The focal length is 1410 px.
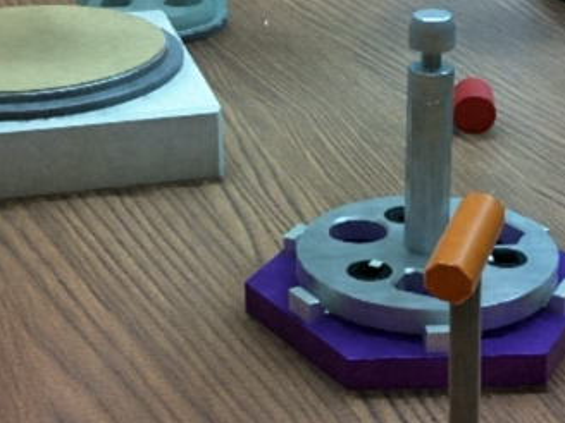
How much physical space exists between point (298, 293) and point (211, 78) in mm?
369

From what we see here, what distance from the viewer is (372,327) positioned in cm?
59.6

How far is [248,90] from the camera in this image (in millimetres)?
923

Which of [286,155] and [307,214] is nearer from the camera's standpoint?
[307,214]

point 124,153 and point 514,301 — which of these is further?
point 124,153

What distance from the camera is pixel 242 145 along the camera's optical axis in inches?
32.84

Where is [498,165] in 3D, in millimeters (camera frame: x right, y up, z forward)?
(122, 26, 801)

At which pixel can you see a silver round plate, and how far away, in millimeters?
(390, 272), 608 millimeters

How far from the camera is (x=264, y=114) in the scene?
88.2cm

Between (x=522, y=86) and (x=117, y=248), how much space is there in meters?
0.34

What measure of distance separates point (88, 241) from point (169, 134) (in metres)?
0.09

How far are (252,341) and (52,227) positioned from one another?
6.31 inches

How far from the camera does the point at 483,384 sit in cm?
58.1

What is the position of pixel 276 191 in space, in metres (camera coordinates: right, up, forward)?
(-0.003, 0.011, 0.771)

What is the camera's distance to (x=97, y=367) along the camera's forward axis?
603 millimetres

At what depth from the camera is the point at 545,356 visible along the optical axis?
57.6 centimetres

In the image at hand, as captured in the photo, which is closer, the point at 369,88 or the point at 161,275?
the point at 161,275

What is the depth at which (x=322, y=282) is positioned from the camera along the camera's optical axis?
0.60 meters

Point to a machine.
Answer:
(145, 122)
